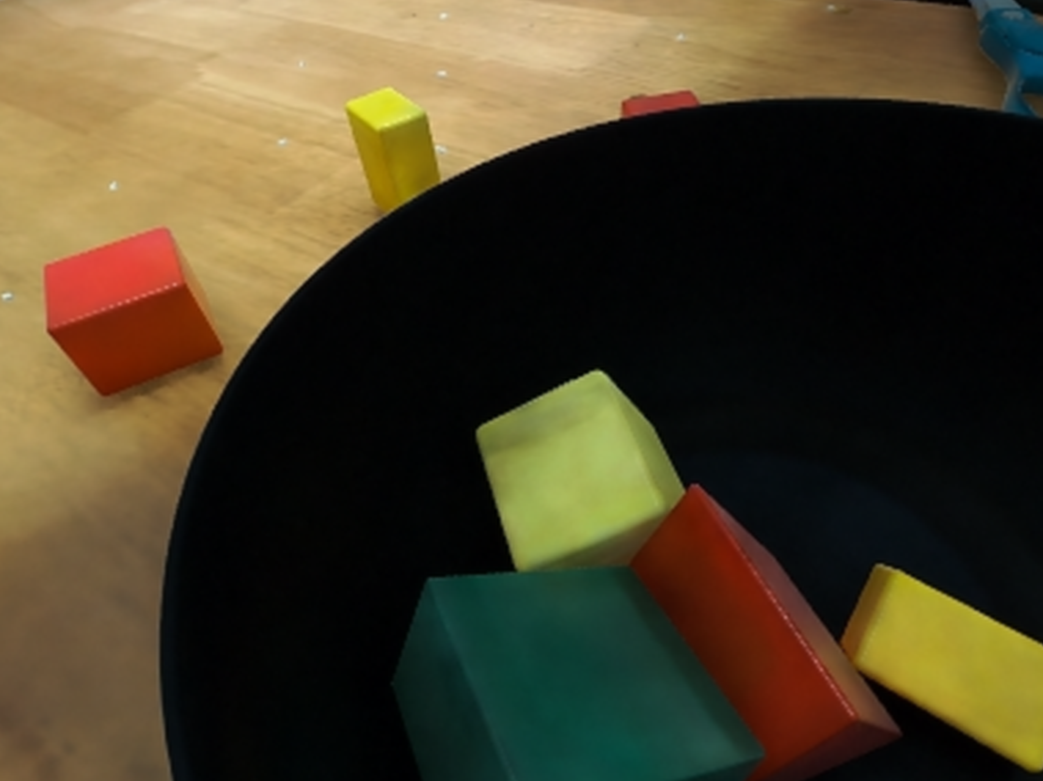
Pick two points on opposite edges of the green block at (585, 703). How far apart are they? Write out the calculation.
True size ≈ 4.5 cm
Edges: (415, 761), (702, 665)
Apparent size = sqrt((702 - 415)^2 + (761 - 665)^2) = 303 px
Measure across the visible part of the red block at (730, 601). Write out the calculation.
True size ≈ 4.6 cm
Edges: (684, 495), (808, 778)
Apparent size = sqrt((808 - 684)^2 + (778 - 495)^2) = 309 px
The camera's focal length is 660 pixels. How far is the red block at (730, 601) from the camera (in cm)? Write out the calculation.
Depth = focal length * true size / apparent size = 660 * 4.6 / 309 = 9.8 cm
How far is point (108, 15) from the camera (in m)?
0.44
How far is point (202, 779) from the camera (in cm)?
6.2
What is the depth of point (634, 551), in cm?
11.8
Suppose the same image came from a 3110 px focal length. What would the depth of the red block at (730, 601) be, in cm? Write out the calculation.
Depth = focal length * true size / apparent size = 3110 * 4.6 / 309 = 46.3 cm
